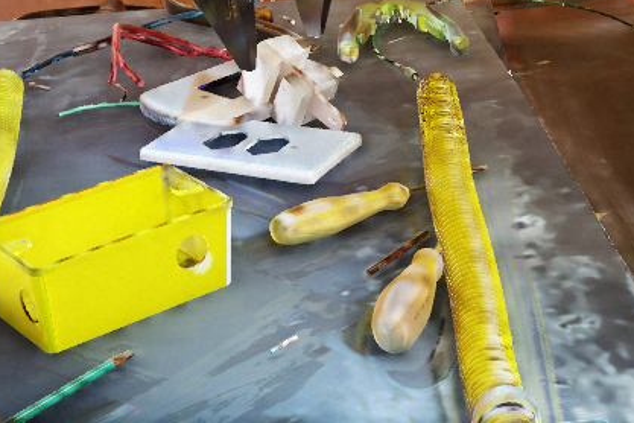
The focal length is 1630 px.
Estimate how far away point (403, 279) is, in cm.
75.6
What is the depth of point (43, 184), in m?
0.949
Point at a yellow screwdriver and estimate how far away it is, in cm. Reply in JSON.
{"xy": [301, 224], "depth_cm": 84.4}
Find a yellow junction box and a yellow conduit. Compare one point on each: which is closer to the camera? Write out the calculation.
Yellow junction box: pixel (43, 283), depth ≈ 74.4 cm
Yellow conduit: pixel (453, 187), depth ≈ 84.2 cm
Depths: 74.4 < 84.2
Closer to the camera: yellow junction box
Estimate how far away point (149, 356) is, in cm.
75.5
